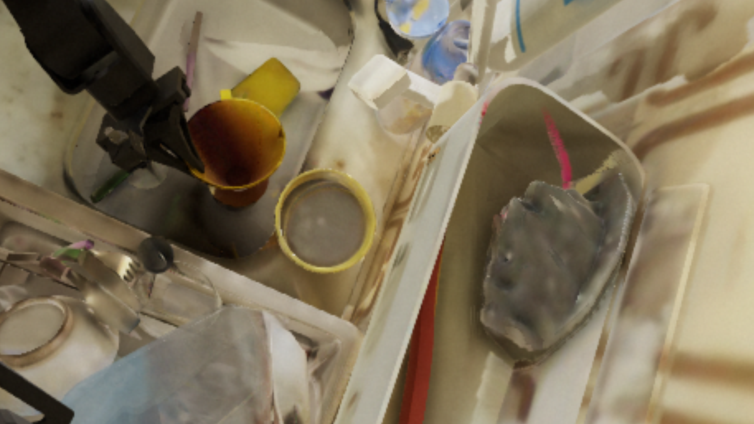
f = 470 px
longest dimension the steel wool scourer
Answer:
9.6 cm
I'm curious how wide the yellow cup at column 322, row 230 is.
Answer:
11.7 cm
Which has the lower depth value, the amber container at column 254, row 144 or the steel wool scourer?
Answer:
The steel wool scourer
